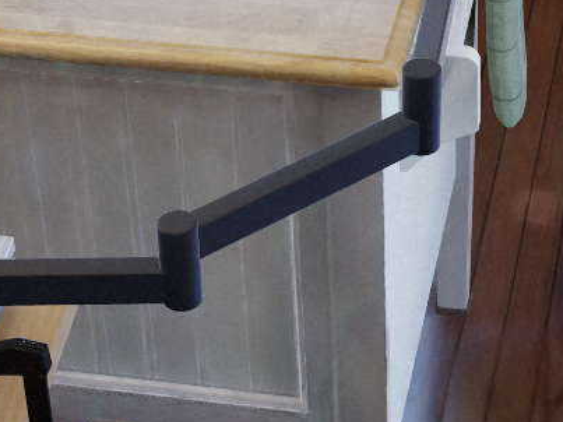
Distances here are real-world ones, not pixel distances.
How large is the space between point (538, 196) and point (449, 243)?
0.337 metres

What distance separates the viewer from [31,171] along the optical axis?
6.843ft

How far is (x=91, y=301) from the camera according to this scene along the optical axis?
48.03 inches

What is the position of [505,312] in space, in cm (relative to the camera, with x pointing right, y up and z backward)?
(31.7, -14.4, -300.1)

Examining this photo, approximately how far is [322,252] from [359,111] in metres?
0.177

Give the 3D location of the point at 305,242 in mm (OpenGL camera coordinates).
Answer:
(23, -31, -2053)

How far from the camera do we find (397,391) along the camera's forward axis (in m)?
2.238

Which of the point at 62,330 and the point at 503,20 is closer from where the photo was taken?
the point at 62,330

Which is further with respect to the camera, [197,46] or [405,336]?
[405,336]

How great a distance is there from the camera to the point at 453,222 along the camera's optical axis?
2.895 m

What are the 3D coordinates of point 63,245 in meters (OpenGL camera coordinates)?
(-0.220, -0.035, -2.138)

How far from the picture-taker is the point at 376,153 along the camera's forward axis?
49.59 inches

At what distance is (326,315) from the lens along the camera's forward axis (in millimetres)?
2106

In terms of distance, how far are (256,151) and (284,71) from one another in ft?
0.435

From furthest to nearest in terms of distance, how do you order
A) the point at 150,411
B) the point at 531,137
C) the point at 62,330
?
the point at 531,137 → the point at 150,411 → the point at 62,330

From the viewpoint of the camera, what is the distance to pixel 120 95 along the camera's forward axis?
78.91 inches

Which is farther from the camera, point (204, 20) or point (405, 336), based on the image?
point (405, 336)

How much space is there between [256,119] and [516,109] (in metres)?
0.528

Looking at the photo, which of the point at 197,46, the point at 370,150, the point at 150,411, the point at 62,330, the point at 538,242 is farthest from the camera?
the point at 538,242

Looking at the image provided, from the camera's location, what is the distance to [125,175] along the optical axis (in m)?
2.064

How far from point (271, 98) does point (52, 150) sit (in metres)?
0.239

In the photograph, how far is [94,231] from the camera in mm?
2117

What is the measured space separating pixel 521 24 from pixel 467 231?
1.666 ft
